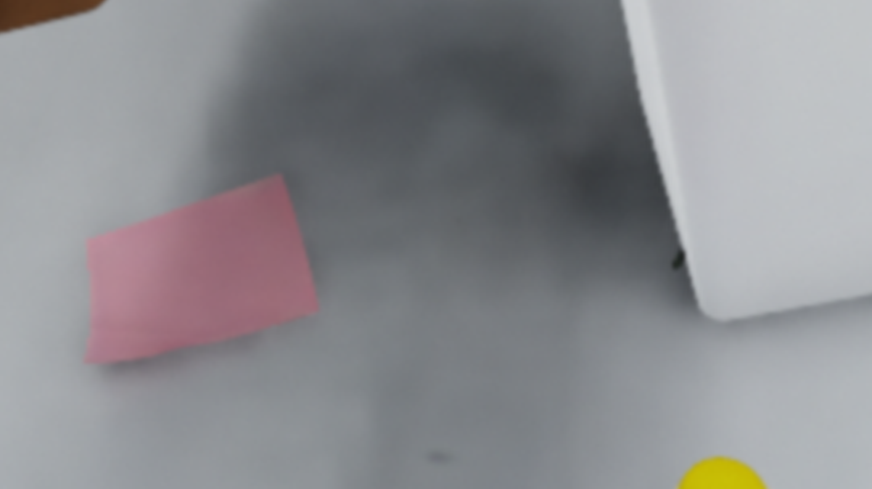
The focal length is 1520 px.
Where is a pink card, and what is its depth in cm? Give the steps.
Position in the image: (172, 271)
Edge pixels: (90, 305), (302, 242)
Span in pixels = √((302 - 90)² + (305 - 242)²) = 221 px
True span ≈ 6.5 cm
Depth = focal length × true span / span in pixels = 1520 × 6.5 / 221 = 44.7 cm
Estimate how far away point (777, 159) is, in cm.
32.5
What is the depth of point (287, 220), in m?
0.44
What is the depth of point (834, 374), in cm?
37.0
